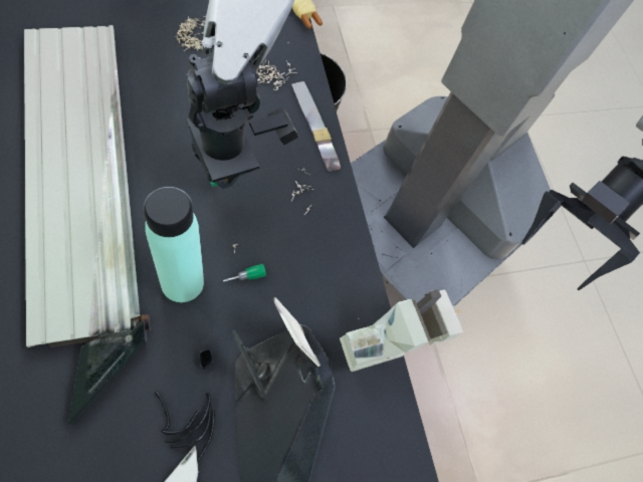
Along whichever side is longest, how long is the pale green bench vice located at (x=365, y=350), in inches? Tell me briefly.
=> About 6.2 inches, I think.
Depth-wise, which is further back, the teal water bottle located at (x=180, y=270) or the pale grooved panel located at (x=71, y=125)? Tell me briefly.
=> The pale grooved panel is the more distant one.
The dark triangular wedge located at (x=115, y=359) — depth, in inches? Tell me briefly.
=> Its depth is about 28.7 inches.
I need the width of the pale green bench vice located at (x=365, y=350). Answer in inches. Tell me briefly.
=> That'd be about 2.4 inches.
